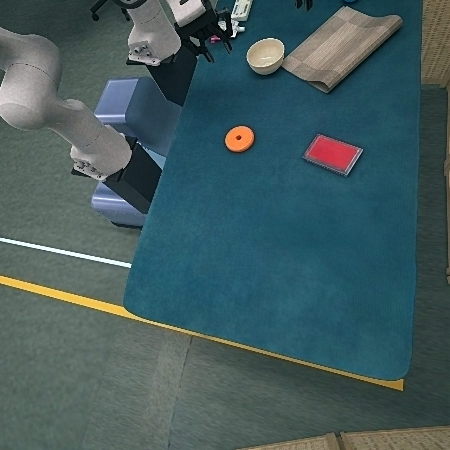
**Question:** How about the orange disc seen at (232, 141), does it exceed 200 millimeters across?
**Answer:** Nope.

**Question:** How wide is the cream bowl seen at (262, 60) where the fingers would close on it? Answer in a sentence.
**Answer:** In reality, the cream bowl seen at (262, 60) is 119 millimeters wide.

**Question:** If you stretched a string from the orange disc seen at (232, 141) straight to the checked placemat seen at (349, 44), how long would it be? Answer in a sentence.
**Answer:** The direct distance between the orange disc seen at (232, 141) and the checked placemat seen at (349, 44) works out to 467 millimeters.

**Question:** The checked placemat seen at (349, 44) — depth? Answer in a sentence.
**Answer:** The distance from the camera to the checked placemat seen at (349, 44) is 947 millimeters.

